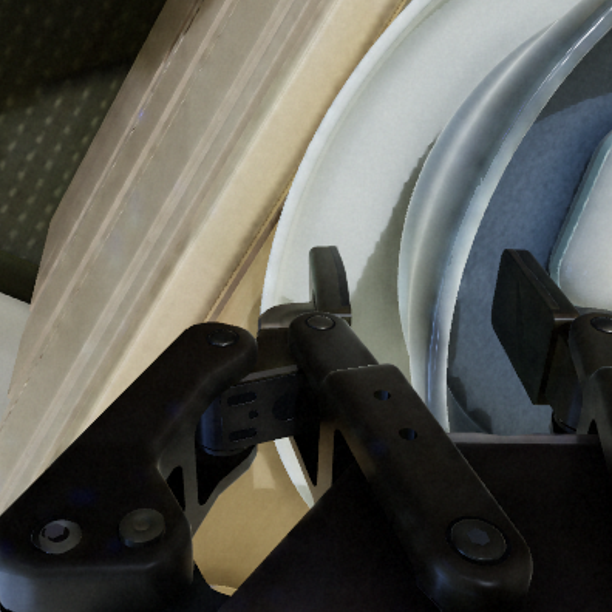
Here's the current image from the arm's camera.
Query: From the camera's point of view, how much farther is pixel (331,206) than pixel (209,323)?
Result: Approx. 76mm
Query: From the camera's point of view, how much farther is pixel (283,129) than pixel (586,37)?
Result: Approx. 96mm
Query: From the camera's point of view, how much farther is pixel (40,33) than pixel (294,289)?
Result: Approx. 590mm
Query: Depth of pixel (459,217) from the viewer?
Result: Approx. 138mm
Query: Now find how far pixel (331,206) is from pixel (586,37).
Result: Approx. 86mm
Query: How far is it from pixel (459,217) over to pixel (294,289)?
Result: Approx. 78mm
